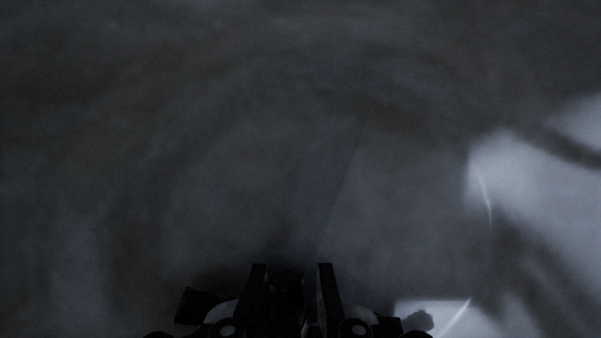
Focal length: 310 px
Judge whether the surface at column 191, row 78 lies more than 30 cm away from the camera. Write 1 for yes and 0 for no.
0

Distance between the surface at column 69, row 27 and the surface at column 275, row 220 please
Approx. 10.7 cm

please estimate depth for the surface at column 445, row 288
Approx. 16.3 cm

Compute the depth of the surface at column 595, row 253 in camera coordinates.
Approx. 11.7 cm

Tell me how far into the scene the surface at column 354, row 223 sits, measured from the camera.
Approx. 15.2 cm

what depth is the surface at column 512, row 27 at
Approx. 8.2 cm

